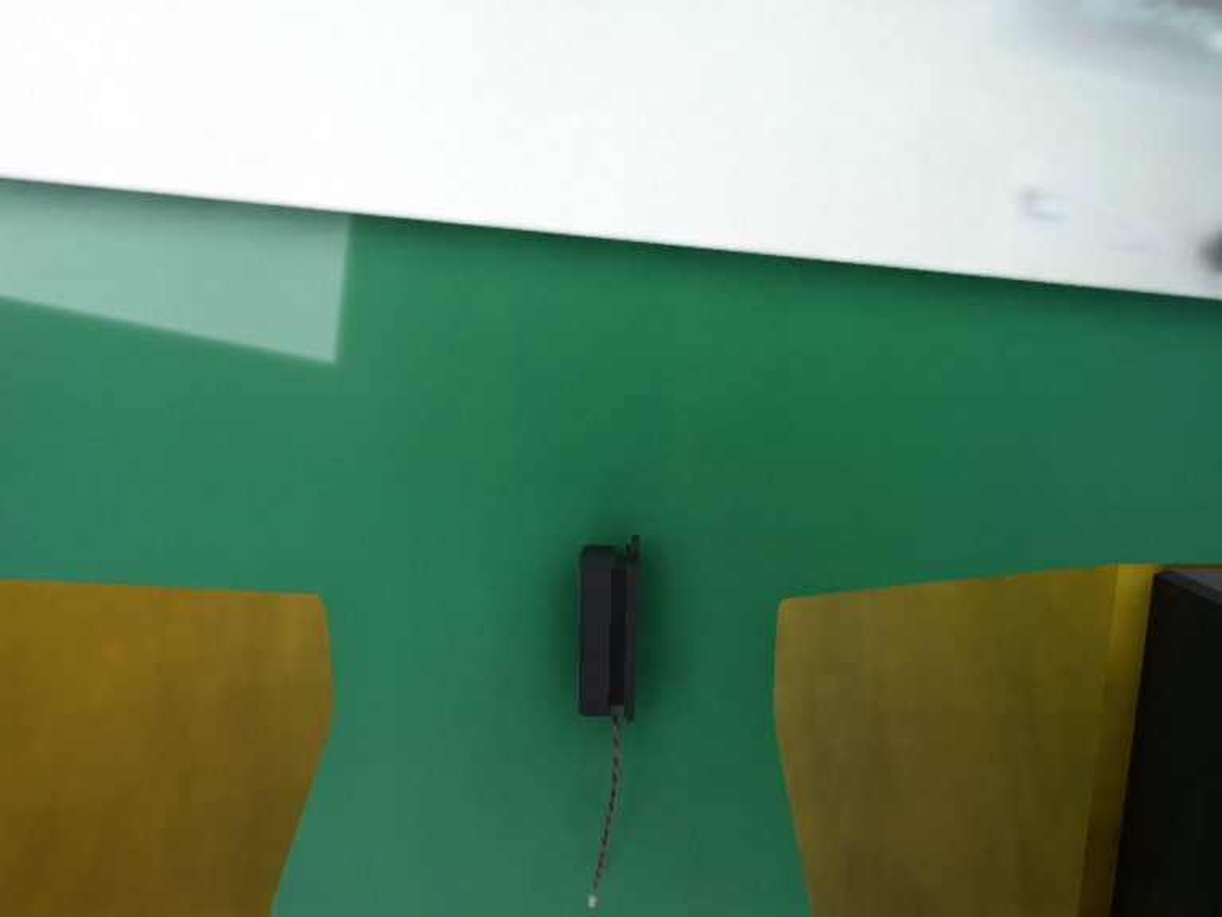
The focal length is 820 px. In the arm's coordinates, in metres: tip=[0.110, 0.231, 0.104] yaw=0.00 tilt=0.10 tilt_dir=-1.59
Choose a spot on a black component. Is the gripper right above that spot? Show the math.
Black component: pixel (597, 620)
Going straight down, the gripper lands at: (571, 526)
Gap right in the image ~ 0.004 m
Gap up in the image ~ -0.011 m
Image right, in the arm's axes = (cos(yaw), sin(yaw)) = (cos(0.00), sin(0.00)) = (1.000, 0.000)
Image up, in the arm's axes = (-sin(yaw), cos(yaw)) = (0.000, 1.000)
Move = gap right * image right + gap up * image up = 0.004 * (1.000, 0.000) + (-0.011) * (0.000, 1.000) = (0.004, -0.011) m
Target = tip + move = (0.110, 0.231) + (0.004, -0.011) = (0.114, 0.220) m
Distance to move = sqrt(0.004**2 + (-0.011)**2) = 0.012 m
Lined up (within 0.02 m)? 0.012 < 0.02, so yes
